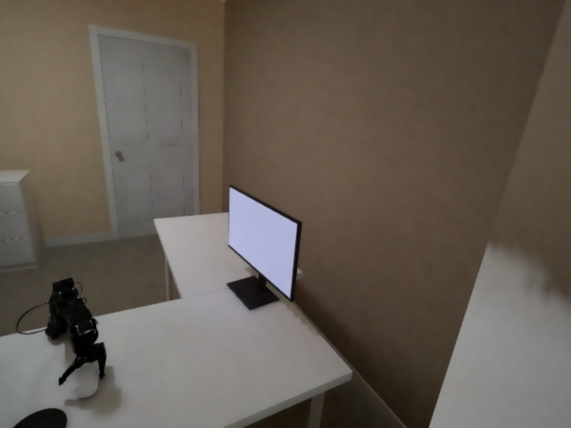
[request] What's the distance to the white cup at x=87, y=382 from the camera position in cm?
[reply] The depth is 82.7 cm.
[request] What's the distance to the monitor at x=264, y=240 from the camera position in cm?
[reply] The depth is 124.3 cm.
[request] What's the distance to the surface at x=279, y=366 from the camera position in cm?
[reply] The depth is 99.8 cm.
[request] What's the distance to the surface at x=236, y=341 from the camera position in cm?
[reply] The depth is 108.9 cm.
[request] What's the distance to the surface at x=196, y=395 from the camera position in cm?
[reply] The depth is 87.5 cm.
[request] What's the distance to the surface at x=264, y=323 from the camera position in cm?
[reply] The depth is 119.0 cm.
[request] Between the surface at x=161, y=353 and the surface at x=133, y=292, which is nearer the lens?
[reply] The surface at x=161, y=353 is closest.
